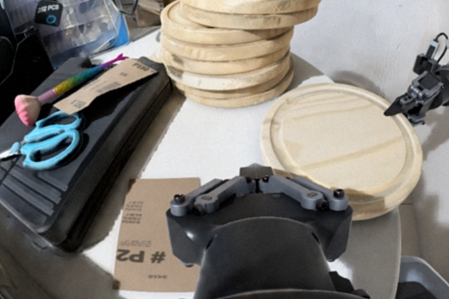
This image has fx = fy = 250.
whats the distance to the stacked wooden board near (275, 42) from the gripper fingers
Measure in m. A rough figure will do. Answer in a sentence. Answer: The fingertips are 0.16 metres from the stacked wooden board near (275, 42).
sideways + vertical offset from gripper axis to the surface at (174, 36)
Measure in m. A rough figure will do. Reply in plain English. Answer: Needs 0.10 metres to the left and 0.14 metres up to point at the surface at (174, 36).
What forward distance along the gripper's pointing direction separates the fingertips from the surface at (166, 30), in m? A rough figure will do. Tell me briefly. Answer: About 0.11 metres.
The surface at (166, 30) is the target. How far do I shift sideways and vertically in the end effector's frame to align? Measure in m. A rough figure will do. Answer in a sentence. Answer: The in-plane displacement from the gripper axis to the surface at (166, 30) amounts to 0.12 metres to the left and 0.15 metres up.
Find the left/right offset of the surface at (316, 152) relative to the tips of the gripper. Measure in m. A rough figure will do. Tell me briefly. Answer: 0.07 metres to the right.
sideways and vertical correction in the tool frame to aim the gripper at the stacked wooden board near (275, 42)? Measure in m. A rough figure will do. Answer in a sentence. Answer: The sideways and vertical offset from the gripper's axis to the stacked wooden board near (275, 42) is 0.03 metres to the right and 0.13 metres up.
